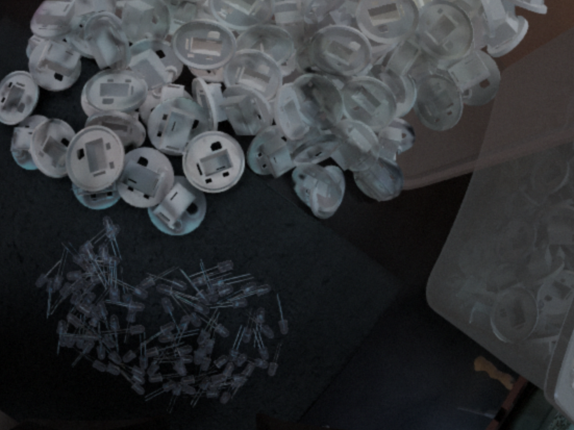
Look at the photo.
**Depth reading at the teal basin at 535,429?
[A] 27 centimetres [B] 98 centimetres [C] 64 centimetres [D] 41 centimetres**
A

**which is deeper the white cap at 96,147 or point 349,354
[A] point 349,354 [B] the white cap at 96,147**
A

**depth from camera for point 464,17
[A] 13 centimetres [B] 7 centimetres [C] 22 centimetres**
A

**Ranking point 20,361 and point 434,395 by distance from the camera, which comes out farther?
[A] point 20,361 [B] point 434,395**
B

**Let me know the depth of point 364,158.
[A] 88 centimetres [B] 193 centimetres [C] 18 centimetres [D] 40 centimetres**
C

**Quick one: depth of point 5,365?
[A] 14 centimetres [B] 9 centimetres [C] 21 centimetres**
A

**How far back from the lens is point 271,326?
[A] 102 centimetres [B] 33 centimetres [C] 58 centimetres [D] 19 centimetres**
D

